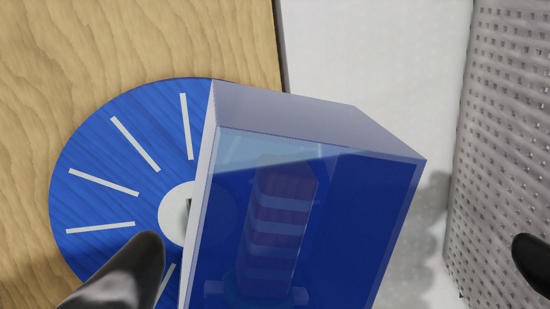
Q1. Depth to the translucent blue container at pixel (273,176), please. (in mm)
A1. 99

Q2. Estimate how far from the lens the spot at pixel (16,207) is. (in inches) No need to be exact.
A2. 6

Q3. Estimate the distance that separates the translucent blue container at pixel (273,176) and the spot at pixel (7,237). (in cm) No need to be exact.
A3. 12

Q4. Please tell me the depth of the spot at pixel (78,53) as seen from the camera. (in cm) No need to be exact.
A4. 14

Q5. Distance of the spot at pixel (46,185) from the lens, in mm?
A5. 152

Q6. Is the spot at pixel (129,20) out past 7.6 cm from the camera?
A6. yes

